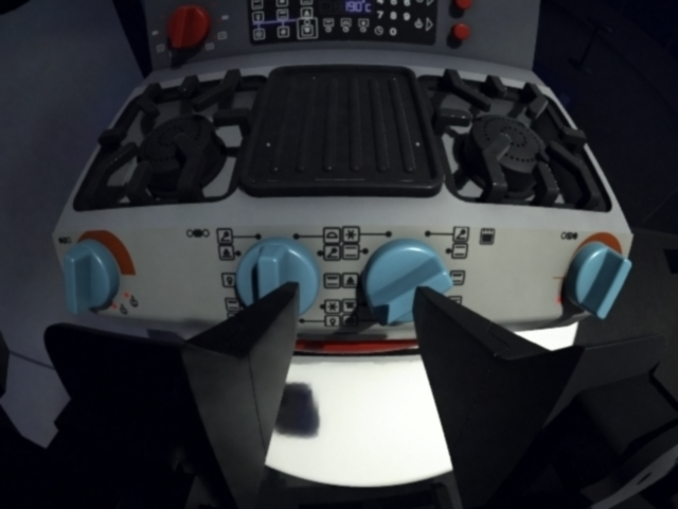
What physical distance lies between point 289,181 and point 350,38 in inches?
6.67

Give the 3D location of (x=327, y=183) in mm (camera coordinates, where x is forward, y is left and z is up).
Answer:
(151, 5, 33)

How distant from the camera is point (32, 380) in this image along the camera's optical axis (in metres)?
0.48

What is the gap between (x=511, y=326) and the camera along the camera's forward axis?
172 mm

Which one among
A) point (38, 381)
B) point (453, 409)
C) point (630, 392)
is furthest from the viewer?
point (38, 381)

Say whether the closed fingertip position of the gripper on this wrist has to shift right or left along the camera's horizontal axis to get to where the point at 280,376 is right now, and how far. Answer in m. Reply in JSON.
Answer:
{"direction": "left", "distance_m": 0.022}

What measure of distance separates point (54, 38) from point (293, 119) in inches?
34.39

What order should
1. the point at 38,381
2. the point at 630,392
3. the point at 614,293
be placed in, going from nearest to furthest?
1. the point at 630,392
2. the point at 614,293
3. the point at 38,381

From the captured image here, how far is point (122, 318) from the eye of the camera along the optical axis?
0.17m

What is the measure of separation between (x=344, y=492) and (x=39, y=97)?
5.796 feet

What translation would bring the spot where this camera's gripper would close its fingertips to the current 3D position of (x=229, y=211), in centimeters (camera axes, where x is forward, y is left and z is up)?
(4.2, 6.1, 3.7)

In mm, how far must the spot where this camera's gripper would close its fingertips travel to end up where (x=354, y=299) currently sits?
50

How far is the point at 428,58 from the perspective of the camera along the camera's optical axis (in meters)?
0.23

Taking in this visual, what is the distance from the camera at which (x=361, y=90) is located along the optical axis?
7.74 inches

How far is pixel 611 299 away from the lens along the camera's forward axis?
0.437 feet

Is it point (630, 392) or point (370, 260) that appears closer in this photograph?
point (630, 392)

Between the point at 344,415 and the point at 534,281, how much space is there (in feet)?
1.19

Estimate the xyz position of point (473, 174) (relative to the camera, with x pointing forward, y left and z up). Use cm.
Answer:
(20.1, -9.0, 5.4)

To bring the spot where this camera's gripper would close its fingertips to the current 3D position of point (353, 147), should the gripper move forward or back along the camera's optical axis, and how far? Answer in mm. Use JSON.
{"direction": "forward", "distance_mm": 55}

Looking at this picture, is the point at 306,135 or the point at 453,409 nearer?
the point at 453,409

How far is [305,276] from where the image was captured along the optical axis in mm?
145

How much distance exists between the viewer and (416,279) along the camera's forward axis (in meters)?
0.14

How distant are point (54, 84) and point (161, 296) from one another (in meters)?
0.84

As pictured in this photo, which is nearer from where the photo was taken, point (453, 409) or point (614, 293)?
point (453, 409)

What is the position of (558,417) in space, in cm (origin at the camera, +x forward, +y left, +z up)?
(4.2, -3.7, -2.8)

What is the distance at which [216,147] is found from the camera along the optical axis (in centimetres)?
20.3

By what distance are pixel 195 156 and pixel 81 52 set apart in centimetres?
91.0
